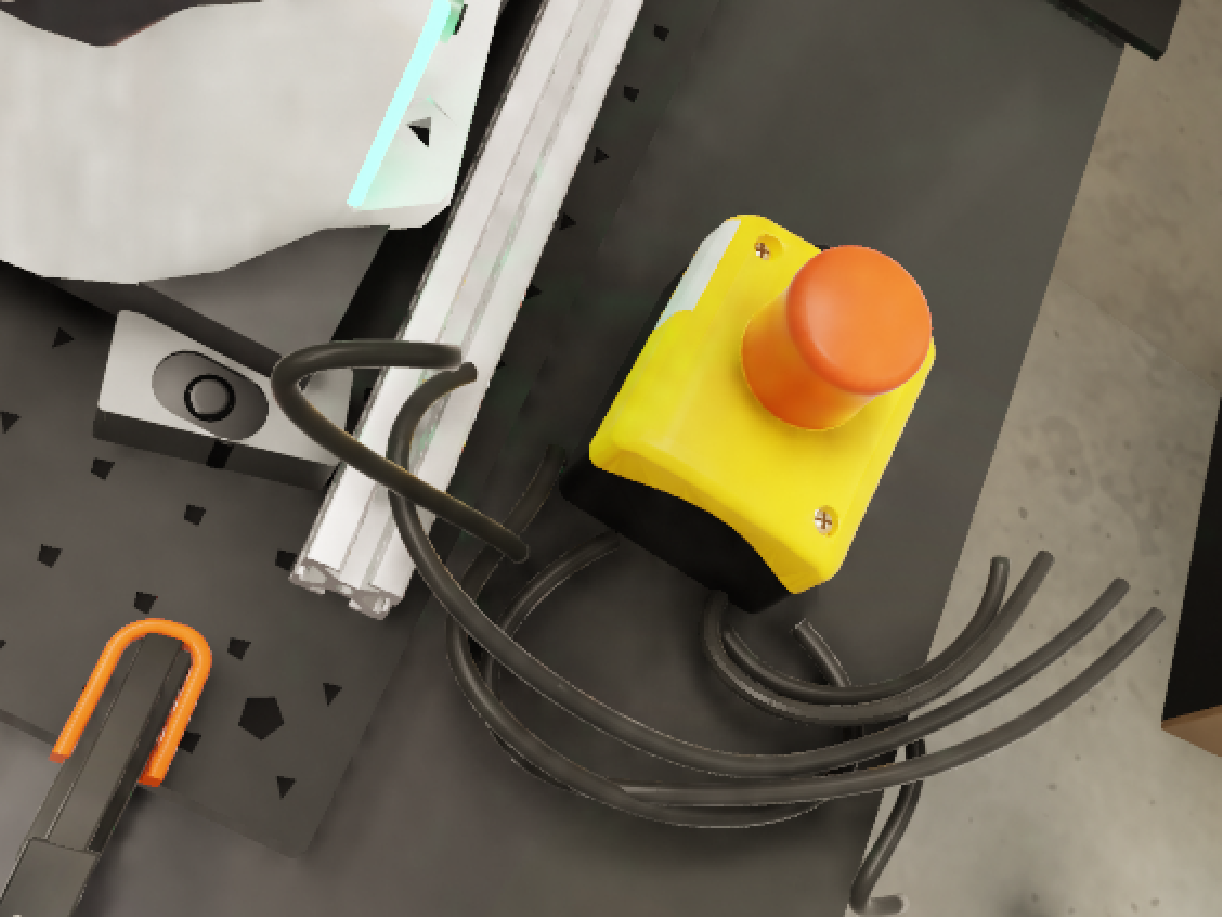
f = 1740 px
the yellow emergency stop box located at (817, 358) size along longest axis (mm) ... 50
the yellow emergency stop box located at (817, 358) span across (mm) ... 35
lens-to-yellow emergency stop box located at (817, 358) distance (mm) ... 413
